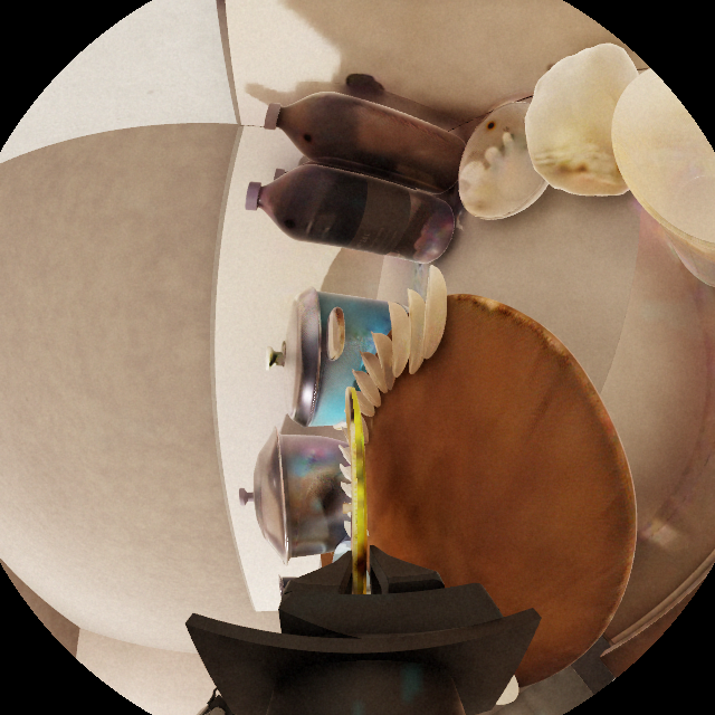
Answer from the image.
Of the spot at <40, 373> and the yellowish lid located at <356, 508>, the camera is farther from the spot at <40, 373>.
Straight-line distance, the dark bottle located at <410, 146> to the cooker located at <297, 380>: 15.2 in.
The photo places the cooker located at <297, 380> at a depth of 15.9 in.
